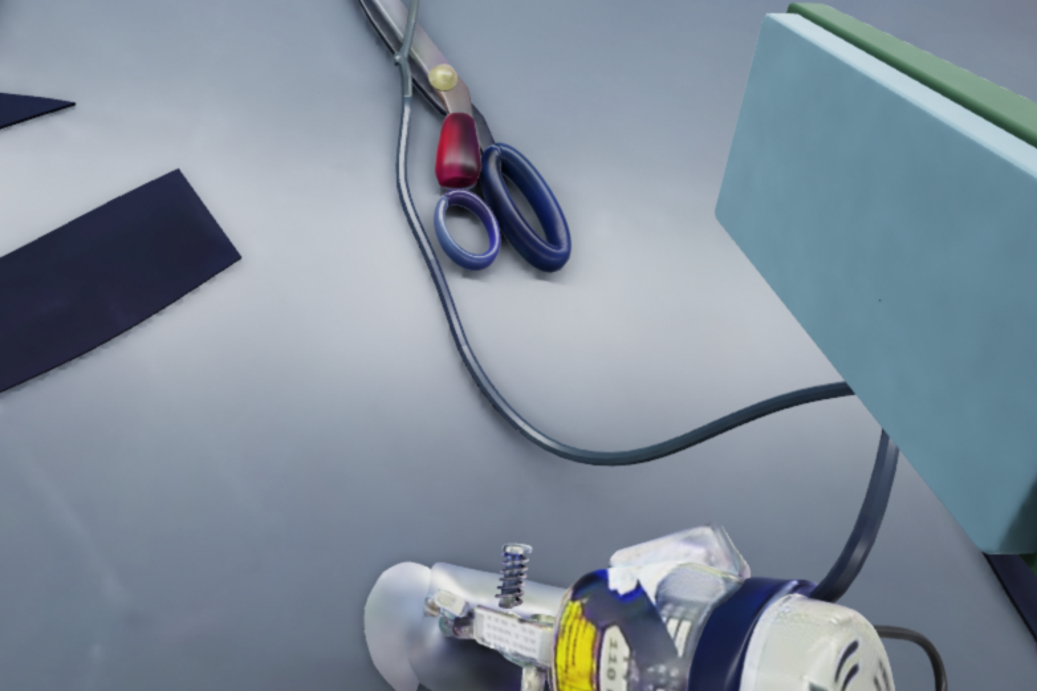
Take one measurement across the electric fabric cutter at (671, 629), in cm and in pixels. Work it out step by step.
Real size ≈ 24.5 cm
Edge pixels: (365, 629), (911, 629)
Size in pixels = 911 − 365 = 546 px
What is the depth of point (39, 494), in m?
0.392
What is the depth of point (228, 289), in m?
0.453
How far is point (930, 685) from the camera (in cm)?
46.6
